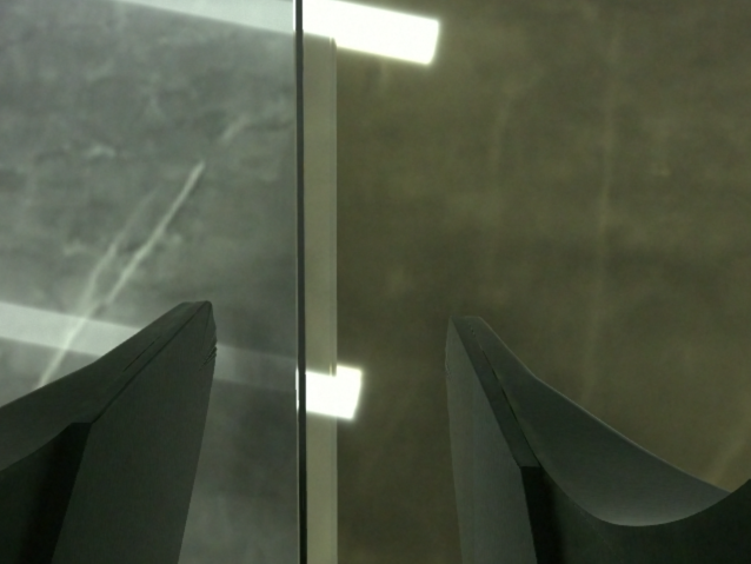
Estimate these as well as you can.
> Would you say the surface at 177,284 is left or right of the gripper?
left
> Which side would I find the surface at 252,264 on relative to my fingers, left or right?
left
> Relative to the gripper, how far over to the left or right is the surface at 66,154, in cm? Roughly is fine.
6 to the left
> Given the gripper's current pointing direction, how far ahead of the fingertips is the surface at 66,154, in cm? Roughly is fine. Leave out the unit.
4
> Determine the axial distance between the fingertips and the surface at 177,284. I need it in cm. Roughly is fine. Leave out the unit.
2
